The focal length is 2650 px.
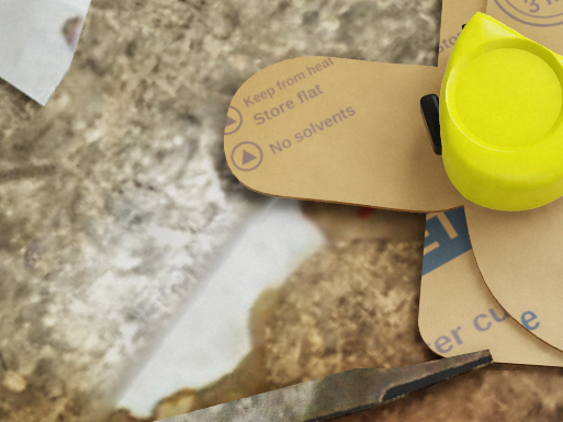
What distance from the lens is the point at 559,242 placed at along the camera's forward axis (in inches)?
47.40

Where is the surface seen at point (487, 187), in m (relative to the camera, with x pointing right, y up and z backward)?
(0.092, 0.010, -1.182)

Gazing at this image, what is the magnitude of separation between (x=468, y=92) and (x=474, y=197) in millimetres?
48

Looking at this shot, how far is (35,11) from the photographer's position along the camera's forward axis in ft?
4.152

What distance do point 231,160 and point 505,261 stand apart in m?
0.136

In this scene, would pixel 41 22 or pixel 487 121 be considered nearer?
pixel 487 121

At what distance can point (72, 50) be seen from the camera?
4.124 feet

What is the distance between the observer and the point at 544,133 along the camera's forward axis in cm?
118.4

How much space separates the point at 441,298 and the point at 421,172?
2.39 inches

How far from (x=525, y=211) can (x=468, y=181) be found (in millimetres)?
40

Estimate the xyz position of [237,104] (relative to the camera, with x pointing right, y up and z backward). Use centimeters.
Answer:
(-2.0, 5.0, -123.8)

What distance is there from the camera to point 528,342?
119.2 centimetres

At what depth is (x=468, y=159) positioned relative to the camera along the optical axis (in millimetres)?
1179

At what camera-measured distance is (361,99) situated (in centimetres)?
123.5

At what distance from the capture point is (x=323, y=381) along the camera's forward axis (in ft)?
3.898
